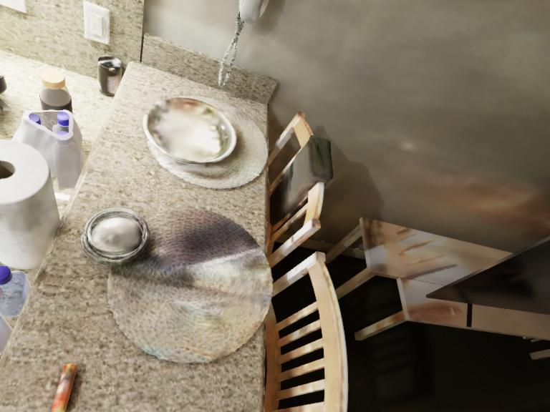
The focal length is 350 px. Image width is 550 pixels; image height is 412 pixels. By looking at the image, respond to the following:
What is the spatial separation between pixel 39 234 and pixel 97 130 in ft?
1.56

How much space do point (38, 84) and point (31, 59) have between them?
117mm

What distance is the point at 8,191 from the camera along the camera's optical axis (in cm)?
60.9

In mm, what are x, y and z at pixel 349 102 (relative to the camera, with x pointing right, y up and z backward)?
(280, 392, -1306)

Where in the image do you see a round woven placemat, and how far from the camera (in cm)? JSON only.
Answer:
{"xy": [210, 315], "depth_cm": 78.5}

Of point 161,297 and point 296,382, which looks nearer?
point 161,297

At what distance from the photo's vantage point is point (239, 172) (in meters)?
1.05

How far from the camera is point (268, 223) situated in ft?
4.21

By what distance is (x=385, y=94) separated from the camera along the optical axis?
127.5cm

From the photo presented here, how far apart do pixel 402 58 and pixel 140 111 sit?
870 millimetres

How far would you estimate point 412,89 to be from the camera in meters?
1.26

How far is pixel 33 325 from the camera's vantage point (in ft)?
2.14

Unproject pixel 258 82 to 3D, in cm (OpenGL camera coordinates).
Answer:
(-5.7, 43.4, -121.2)

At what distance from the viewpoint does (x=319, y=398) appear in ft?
5.71

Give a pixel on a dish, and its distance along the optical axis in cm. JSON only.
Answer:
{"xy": [213, 132], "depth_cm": 109.5}

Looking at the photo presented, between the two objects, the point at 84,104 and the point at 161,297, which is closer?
the point at 161,297

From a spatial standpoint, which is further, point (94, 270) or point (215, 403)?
point (94, 270)

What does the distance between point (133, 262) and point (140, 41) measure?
0.73m

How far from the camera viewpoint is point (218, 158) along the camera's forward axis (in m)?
1.00
